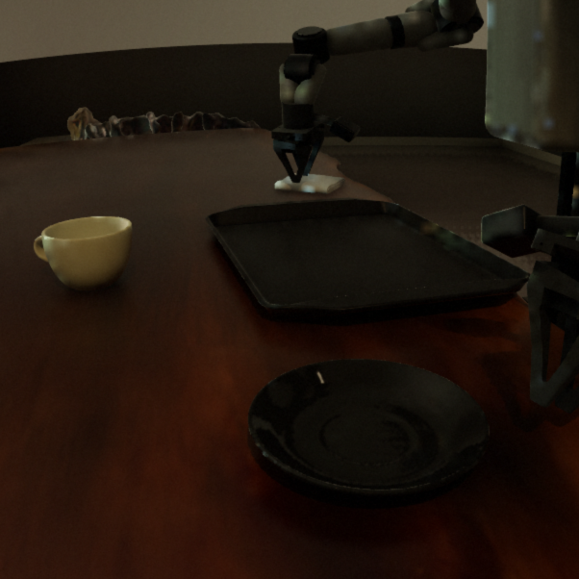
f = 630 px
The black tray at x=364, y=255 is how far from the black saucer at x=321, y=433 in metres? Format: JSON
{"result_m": 0.401}
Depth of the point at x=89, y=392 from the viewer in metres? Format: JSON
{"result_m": 0.463}
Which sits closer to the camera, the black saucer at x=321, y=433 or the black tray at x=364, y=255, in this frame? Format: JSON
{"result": "black saucer"}
